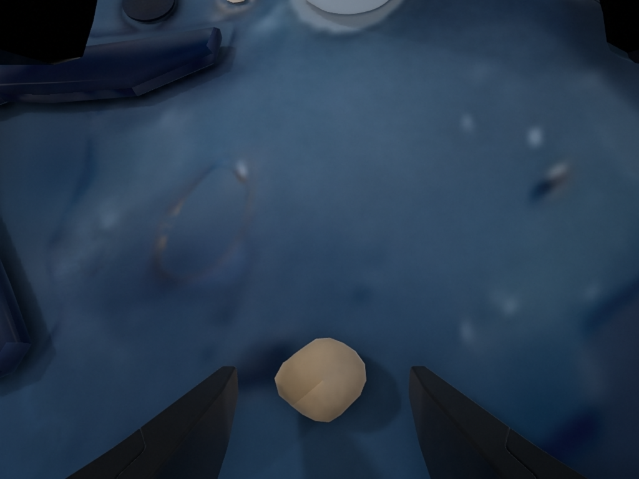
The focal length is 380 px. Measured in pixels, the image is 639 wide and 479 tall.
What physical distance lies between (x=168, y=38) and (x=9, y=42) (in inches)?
7.89

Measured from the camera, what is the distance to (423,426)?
0.098 meters

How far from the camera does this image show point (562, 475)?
6.5cm

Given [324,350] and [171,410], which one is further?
[324,350]

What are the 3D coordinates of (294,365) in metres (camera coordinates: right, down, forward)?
(-0.008, 0.040, 0.119)

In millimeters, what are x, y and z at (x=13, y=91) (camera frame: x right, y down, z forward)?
(-141, -68, 174)

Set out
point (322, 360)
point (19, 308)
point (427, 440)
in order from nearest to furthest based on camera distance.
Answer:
1. point (427, 440)
2. point (322, 360)
3. point (19, 308)

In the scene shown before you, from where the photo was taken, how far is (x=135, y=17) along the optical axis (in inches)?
7.92

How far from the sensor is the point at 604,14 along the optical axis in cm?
1.3

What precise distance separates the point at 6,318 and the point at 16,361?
1.6 centimetres

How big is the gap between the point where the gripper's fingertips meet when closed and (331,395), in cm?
0.5

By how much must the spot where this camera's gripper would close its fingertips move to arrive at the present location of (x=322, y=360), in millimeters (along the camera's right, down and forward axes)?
(0, -5, 4)

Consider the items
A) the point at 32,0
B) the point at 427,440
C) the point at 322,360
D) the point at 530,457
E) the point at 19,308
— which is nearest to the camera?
the point at 32,0

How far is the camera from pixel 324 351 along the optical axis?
0.120 meters

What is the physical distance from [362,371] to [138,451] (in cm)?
7.1

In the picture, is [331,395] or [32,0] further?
[331,395]

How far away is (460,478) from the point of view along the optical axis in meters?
0.080

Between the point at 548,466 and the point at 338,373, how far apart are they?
0.198 feet

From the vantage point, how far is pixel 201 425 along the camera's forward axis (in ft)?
0.277

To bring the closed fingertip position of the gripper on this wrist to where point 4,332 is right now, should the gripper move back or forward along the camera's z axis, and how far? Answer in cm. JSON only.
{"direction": "forward", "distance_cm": 2.1}

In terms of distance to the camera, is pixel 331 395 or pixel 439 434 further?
pixel 331 395

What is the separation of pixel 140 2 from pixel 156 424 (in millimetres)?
218

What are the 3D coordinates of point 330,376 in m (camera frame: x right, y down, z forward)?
(0.003, 0.042, 0.115)

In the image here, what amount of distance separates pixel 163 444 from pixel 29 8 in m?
0.079

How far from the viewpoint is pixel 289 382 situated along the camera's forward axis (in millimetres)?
118

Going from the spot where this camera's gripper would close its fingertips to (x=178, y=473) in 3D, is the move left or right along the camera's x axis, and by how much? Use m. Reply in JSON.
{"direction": "left", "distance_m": 0.029}

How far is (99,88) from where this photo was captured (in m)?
0.175
